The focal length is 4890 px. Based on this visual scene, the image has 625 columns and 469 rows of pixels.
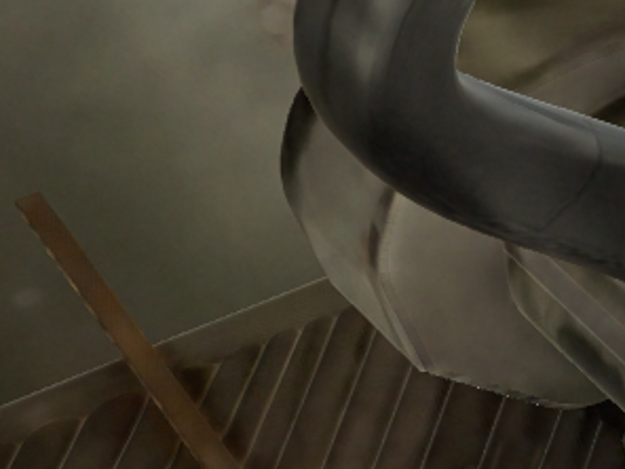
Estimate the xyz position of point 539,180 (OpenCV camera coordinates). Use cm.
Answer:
(5.6, -1.3, 121.3)

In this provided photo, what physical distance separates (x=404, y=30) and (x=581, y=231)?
0.326 feet

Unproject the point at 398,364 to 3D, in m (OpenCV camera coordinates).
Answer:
(0.034, 0.051, 1.923)

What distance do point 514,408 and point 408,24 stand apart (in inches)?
29.70

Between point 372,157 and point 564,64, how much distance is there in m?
0.237

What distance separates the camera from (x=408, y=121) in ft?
3.853

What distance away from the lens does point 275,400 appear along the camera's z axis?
6.264ft

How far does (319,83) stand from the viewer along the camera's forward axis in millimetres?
1180

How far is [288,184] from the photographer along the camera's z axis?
144.6cm

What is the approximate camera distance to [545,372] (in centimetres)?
148.6

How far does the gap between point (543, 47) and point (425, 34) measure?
0.259 m

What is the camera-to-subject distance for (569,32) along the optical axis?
4.663 feet

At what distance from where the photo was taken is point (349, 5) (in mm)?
1162

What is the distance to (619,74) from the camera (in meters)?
1.428
